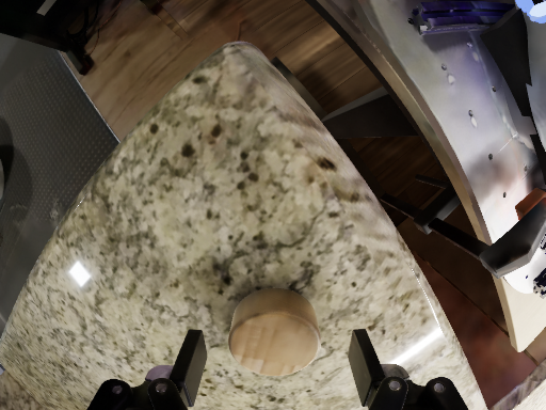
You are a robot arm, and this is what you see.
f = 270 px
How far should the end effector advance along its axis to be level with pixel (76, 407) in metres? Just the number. 0.011
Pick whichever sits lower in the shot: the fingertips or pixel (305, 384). pixel (305, 384)
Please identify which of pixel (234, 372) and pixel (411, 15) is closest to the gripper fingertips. pixel (234, 372)
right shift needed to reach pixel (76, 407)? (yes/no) no
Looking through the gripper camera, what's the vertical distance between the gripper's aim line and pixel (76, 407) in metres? 0.170 down
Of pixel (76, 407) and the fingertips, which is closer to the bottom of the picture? pixel (76, 407)
